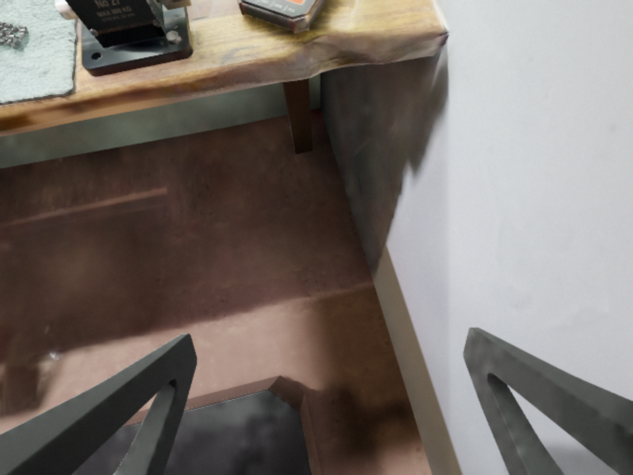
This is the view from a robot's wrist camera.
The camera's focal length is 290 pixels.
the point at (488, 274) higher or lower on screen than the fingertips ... Higher
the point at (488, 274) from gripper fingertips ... 12 inches
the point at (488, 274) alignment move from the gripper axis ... Right 8 inches, down 4 inches
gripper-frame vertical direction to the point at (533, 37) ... Up
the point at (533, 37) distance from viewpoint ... 9 inches
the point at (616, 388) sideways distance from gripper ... Right 9 inches
